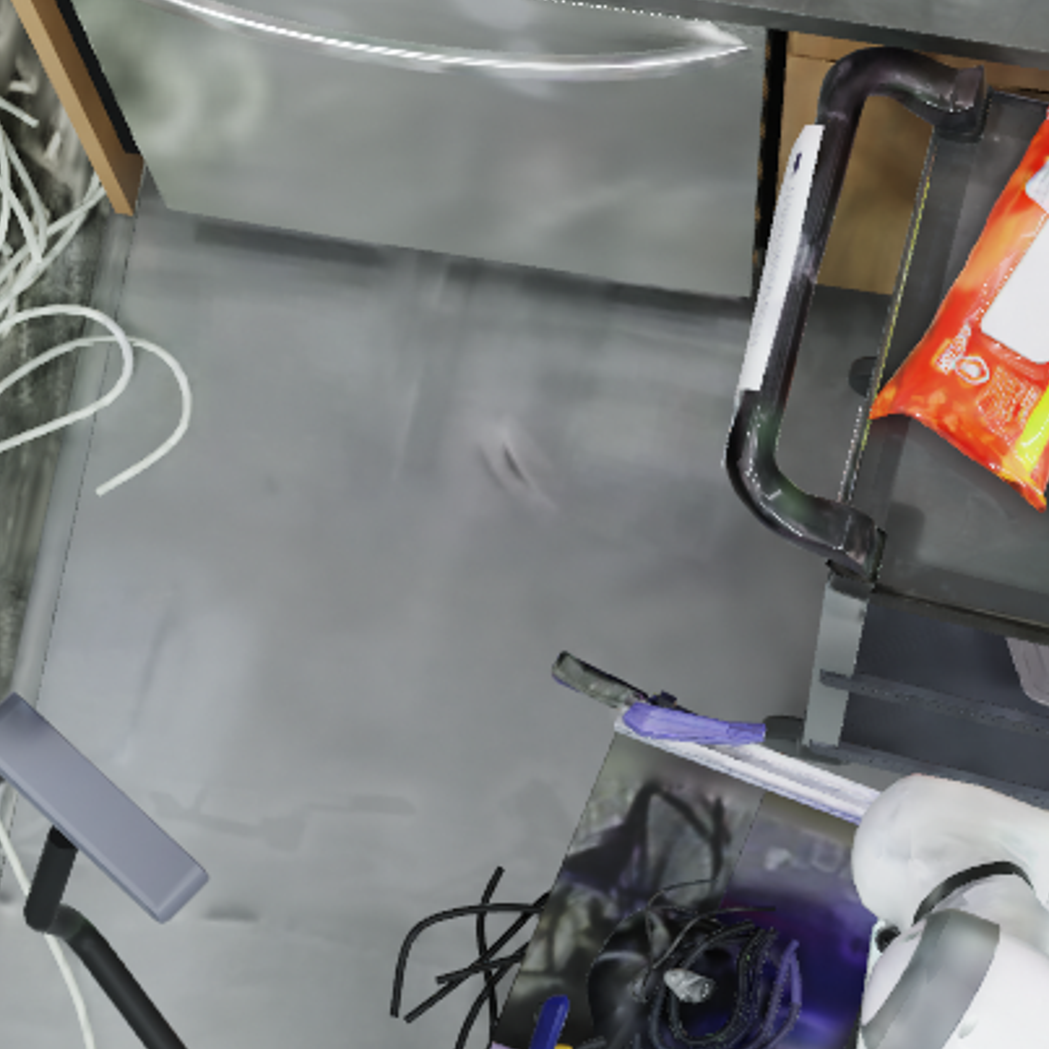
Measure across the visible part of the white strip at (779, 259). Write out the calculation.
Physical size ≈ 21.1 cm
Opposite edges: (752, 387), (808, 125)
Apparent size = sqrt((808 - 752)^2 + (387 - 125)^2) = 268 px
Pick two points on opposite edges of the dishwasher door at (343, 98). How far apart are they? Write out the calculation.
Physical size ≈ 59.8 cm
Opposite edges: (96, 58), (764, 166)
Apparent size = sqrt((764 - 96)^2 + (166 - 58)^2) = 677 px
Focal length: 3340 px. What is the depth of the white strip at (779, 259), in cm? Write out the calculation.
Depth = focal length * physical size / apparent size = 3340 * 21.1 / 268 = 263.0 cm
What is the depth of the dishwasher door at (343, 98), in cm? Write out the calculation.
Depth = focal length * physical size / apparent size = 3340 * 59.8 / 677 = 295.0 cm
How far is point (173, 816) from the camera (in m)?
3.327
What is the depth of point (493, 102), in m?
2.908
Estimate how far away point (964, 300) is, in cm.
257.7
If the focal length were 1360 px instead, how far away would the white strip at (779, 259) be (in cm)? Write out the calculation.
Depth = focal length * physical size / apparent size = 1360 * 21.1 / 268 = 107.1 cm
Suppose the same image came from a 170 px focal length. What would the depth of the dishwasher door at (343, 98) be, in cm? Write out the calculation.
Depth = focal length * physical size / apparent size = 170 * 59.8 / 677 = 15.0 cm
